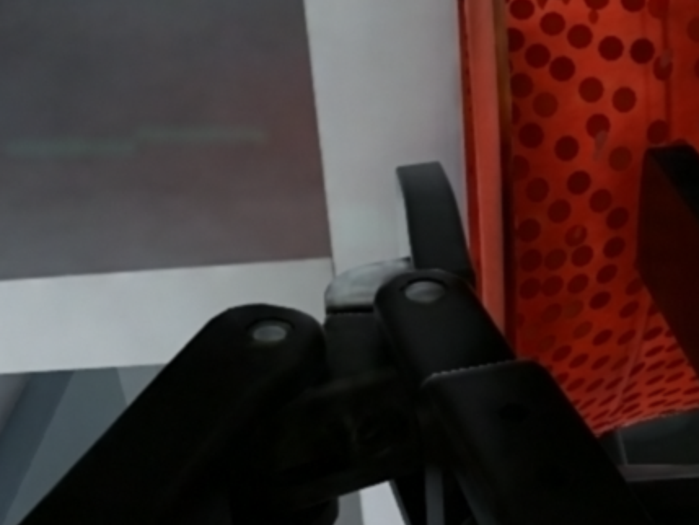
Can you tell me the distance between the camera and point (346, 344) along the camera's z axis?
123 millimetres

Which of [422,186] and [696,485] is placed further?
[422,186]

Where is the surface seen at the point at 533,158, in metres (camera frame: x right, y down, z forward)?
(0.034, -0.019, 0.196)

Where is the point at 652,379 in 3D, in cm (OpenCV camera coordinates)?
(7.2, 2.8, 25.4)

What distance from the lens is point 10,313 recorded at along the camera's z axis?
214 millimetres

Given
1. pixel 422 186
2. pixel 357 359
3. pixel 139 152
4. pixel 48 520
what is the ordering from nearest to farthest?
1. pixel 48 520
2. pixel 357 359
3. pixel 422 186
4. pixel 139 152

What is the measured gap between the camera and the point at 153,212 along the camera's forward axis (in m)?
0.234

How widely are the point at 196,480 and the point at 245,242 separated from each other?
12.2 centimetres

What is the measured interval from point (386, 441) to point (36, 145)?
0.188 m

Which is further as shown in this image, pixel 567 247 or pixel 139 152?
pixel 139 152

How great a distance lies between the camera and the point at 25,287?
0.693ft

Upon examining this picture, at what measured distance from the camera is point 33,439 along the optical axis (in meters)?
0.460

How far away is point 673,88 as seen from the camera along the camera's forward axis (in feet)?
0.656

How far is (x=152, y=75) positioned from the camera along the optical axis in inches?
12.95

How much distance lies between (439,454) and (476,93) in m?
0.095

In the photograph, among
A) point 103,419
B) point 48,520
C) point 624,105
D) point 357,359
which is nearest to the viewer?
point 48,520

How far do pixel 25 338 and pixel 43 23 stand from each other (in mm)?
225

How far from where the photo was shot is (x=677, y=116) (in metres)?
0.201

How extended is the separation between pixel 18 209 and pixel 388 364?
0.150 m

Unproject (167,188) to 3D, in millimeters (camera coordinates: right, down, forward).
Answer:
(-43, -17, 246)

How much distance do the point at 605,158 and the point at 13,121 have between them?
179 millimetres

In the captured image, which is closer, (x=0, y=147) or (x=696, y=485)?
(x=696, y=485)

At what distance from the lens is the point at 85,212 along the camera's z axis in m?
0.238
